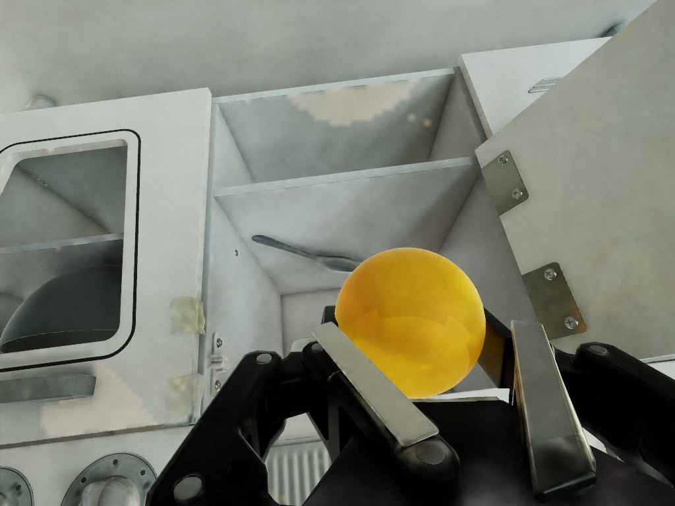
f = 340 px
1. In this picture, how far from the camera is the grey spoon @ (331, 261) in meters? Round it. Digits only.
0.44
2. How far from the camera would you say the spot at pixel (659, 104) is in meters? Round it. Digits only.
0.18
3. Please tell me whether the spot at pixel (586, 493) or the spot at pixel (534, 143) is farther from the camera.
spot at pixel (534, 143)
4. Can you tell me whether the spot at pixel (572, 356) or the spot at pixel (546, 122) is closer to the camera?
spot at pixel (572, 356)
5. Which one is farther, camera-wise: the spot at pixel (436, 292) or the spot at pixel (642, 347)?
spot at pixel (642, 347)
